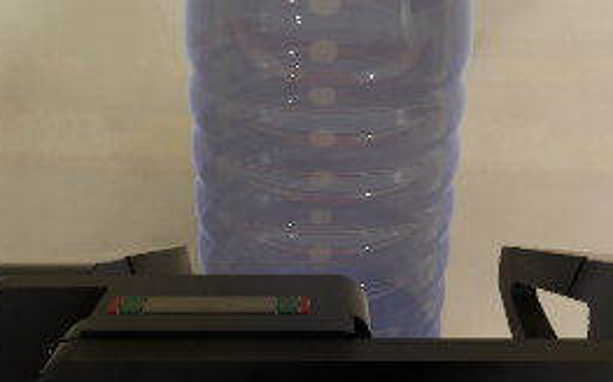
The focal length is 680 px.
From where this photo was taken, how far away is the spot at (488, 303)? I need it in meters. 0.274 m
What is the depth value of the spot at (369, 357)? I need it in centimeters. 10.4 cm
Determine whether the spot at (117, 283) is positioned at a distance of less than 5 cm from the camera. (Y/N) N
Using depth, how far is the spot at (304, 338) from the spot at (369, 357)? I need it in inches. 0.4 in
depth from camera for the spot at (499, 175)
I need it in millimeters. 247 mm
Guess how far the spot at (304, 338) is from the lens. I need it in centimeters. 10.8 cm
